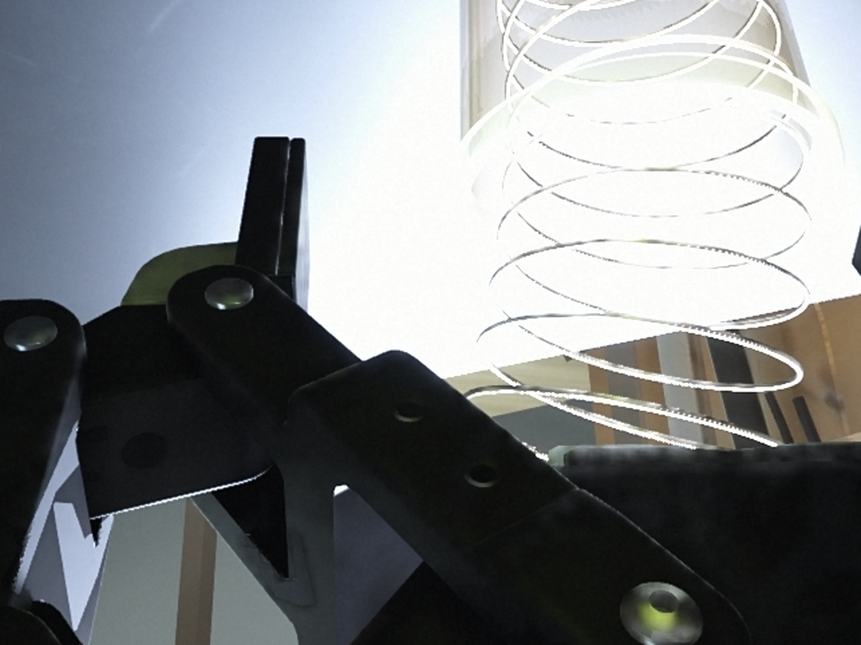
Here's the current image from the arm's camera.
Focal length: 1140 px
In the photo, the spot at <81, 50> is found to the left of the gripper.
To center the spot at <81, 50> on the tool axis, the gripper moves 9.0 cm to the left and 1.1 cm down.
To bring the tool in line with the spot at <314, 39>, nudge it left.
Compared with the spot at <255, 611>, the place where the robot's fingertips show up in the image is higher.
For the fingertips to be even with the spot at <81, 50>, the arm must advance 7.7 cm.
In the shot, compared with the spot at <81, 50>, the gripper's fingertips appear lower.
